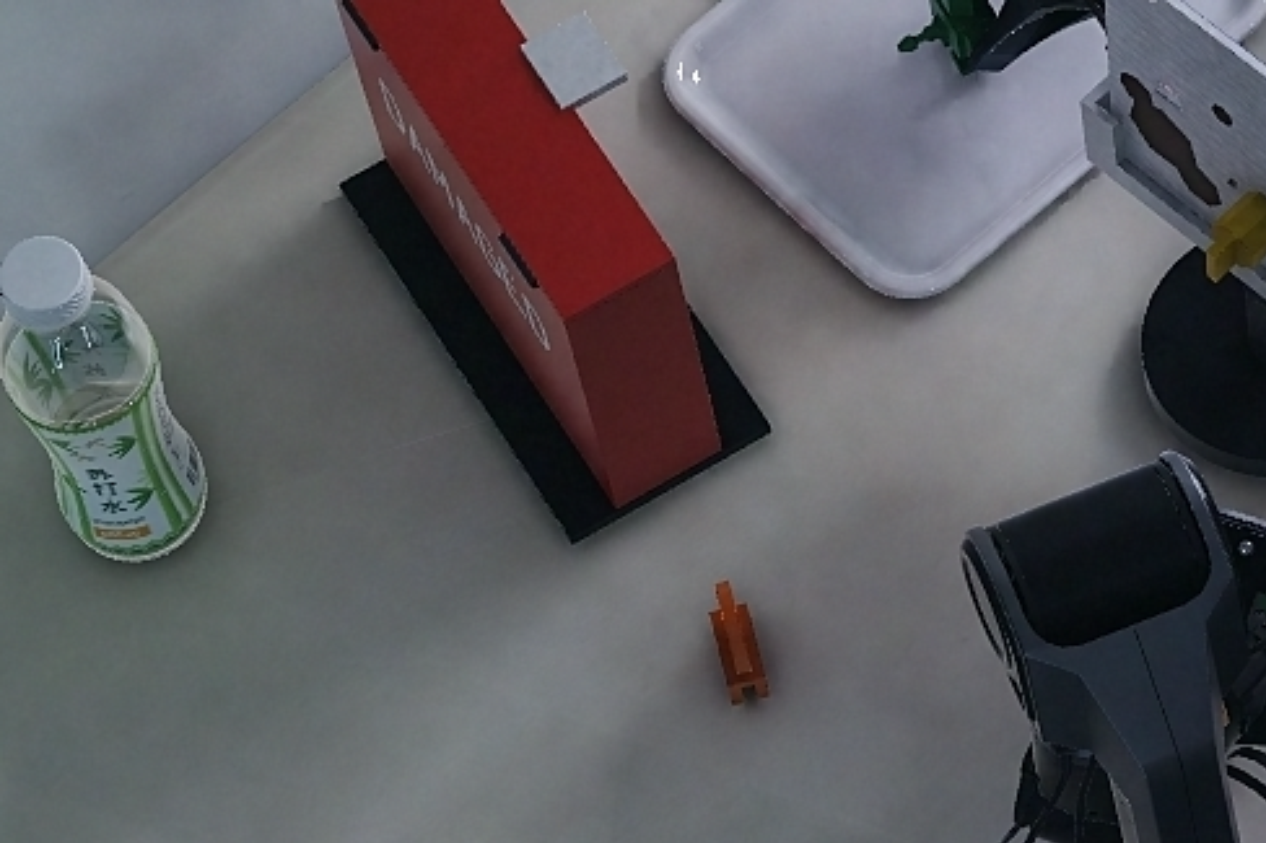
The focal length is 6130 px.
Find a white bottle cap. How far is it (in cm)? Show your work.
Location: (37, 265)
Opposite edges: (45, 236), (45, 326)
Apparent span = 326 - 236 = 90 px
Actual span ≈ 4.1 cm
Depth = focal length * actual span / apparent span = 6130 * 4.1 / 90 = 279.3 cm
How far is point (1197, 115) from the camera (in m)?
2.776
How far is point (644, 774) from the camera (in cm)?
284.5
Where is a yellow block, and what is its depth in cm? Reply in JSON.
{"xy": [1254, 211], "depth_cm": 277.8}
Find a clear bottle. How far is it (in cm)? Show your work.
Location: (118, 387)
Opposite edges: (44, 448), (165, 400)
Apparent span = sqrt((165 - 44)^2 + (448 - 400)^2) = 130 px
Actual span ≈ 6.0 cm
Depth = focal length * actual span / apparent span = 6130 * 6.0 / 130 = 282.9 cm
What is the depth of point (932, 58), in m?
3.005
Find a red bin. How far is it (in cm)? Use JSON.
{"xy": [595, 294], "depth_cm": 273.9}
